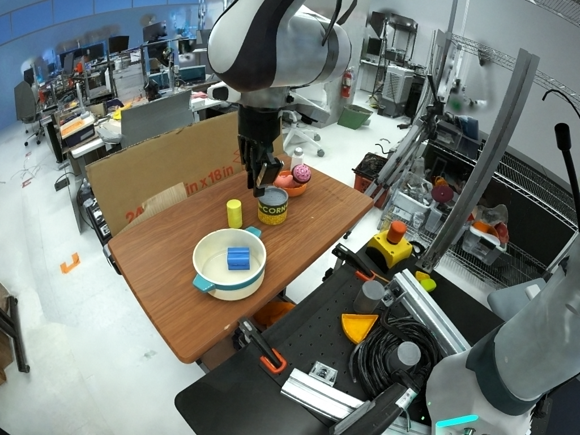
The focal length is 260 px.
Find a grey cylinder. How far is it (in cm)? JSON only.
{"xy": [371, 290], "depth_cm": 43.3}
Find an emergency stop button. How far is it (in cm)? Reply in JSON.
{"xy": [393, 247], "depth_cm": 54.1}
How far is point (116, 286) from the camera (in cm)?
119.7
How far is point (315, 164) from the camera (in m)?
2.344
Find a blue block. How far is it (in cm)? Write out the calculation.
Location: (239, 255)
Edges: (238, 247), (238, 270)
Span in pixels = 270 - 247 = 23 px
True span ≈ 4.1 cm
Depth = focal length × true span / span in pixels = 260 × 4.1 / 23 = 46.3 cm
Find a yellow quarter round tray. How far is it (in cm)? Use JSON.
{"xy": [357, 331], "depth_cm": 42.8}
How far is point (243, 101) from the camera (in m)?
0.362
